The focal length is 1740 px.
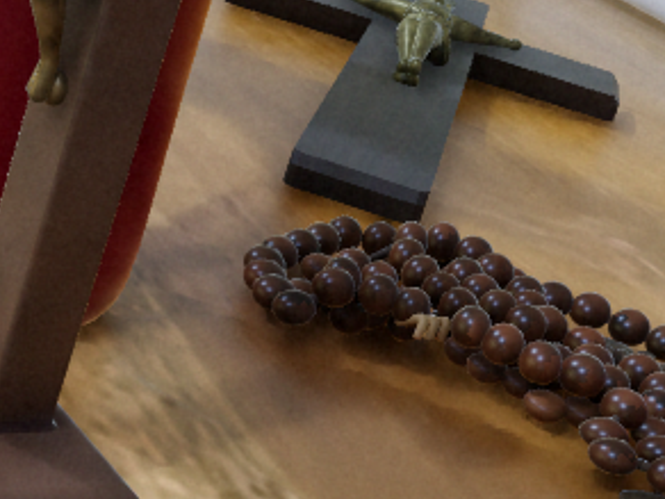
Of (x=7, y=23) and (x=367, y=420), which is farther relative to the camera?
(x=367, y=420)

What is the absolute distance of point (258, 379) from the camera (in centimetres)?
34.1

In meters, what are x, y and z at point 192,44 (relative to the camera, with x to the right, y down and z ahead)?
(-0.026, -0.038, 0.321)

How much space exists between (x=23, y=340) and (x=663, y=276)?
26.0 cm

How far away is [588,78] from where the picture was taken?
622 mm

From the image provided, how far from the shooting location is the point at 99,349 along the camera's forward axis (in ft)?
1.087

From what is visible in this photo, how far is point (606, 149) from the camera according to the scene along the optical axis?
585 mm

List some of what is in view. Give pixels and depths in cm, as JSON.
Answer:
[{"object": "dark wooden crucifix", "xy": [370, 167], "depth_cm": 45.7}, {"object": "brown bead rosary", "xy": [481, 306], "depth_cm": 38.1}]

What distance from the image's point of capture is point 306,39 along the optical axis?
1.982 feet

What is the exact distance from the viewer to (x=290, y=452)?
31.6 centimetres

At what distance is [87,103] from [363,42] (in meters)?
0.342

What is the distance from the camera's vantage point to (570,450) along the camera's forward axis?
0.354 m

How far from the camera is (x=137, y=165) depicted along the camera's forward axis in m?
0.320

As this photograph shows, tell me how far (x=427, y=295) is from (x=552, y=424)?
37 mm

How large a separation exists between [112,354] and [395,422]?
57 mm

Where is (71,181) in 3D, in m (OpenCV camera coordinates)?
(-0.037, -0.010, 0.246)

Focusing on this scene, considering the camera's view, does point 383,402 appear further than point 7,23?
Yes
